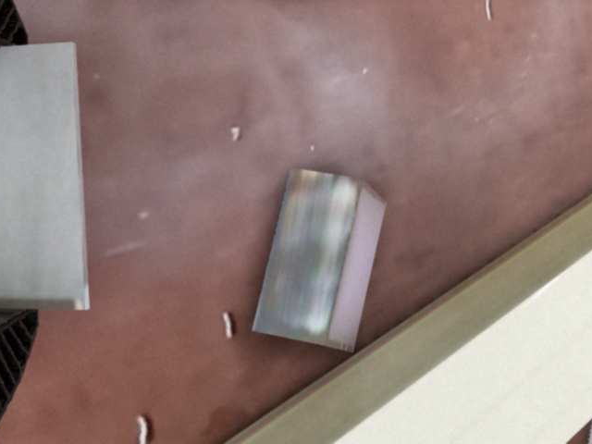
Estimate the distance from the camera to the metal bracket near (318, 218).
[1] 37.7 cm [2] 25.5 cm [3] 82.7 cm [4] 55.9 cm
[2]
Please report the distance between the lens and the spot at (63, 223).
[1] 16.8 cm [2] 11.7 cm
[1]
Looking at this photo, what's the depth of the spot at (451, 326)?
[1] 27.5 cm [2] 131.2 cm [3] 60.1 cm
[1]
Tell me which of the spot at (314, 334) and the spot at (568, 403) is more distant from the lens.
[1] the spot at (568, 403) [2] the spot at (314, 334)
[1]
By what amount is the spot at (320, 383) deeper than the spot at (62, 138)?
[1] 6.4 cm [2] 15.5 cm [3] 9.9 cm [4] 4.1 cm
[3]
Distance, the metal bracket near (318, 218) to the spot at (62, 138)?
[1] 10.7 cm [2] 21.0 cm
[1]
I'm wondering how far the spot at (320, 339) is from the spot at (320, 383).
2.6 cm
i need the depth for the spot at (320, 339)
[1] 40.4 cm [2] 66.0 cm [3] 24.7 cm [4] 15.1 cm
[3]
